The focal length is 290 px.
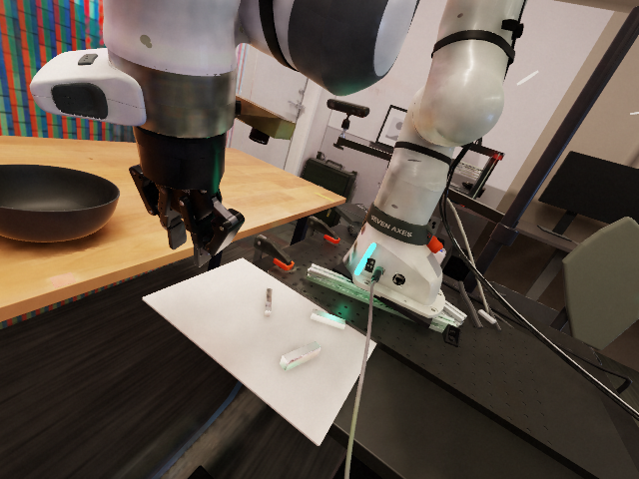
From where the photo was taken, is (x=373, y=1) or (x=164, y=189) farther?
(x=164, y=189)

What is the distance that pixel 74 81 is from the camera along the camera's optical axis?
7.30 inches

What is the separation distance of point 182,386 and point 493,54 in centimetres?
124.5

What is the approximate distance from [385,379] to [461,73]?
0.432 meters

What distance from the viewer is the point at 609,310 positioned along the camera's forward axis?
111.5 centimetres

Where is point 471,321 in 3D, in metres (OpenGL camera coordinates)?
(0.325, -0.176, -0.612)

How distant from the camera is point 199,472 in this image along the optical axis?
2.450ft

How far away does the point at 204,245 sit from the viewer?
32.6cm

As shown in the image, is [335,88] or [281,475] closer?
[335,88]

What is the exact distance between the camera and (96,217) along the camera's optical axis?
1.334 feet

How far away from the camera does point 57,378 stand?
3.041ft

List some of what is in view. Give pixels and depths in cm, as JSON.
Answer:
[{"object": "black bowl", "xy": [73, 206], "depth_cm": 48.2}, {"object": "short bar", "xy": [298, 358], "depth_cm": 37.0}]

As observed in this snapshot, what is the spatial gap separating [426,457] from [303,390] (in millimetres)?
159

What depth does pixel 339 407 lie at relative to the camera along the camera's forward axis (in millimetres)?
344

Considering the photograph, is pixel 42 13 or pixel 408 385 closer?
pixel 408 385

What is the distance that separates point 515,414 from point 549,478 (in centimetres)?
7.3

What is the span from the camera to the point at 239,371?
344 mm

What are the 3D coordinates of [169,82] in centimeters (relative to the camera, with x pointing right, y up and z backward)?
(-9.9, 10.4, -19.0)
